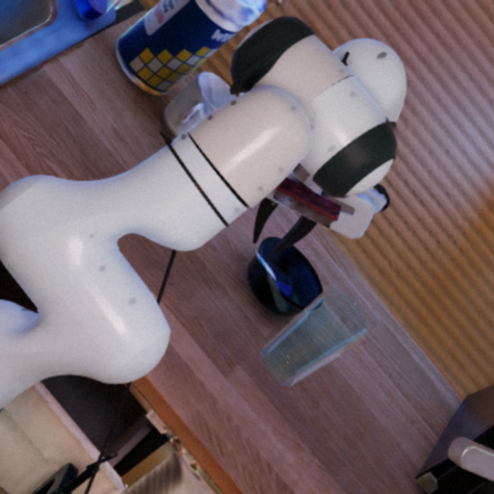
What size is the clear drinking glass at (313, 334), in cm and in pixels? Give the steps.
True size ≈ 15.0 cm
Endpoints: (263, 367), (357, 306)
Apparent size = √((357 − 263)² + (367 − 306)²) = 112 px
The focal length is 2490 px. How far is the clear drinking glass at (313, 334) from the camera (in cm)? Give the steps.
Distance = focal length × true size ÷ apparent size = 2490 × 15.0 ÷ 112 = 333.5 cm
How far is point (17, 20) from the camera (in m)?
3.507
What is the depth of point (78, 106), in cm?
336.9
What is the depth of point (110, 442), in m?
3.358
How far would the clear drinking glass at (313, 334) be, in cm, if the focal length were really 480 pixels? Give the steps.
Distance = focal length × true size ÷ apparent size = 480 × 15.0 ÷ 112 = 64.3 cm
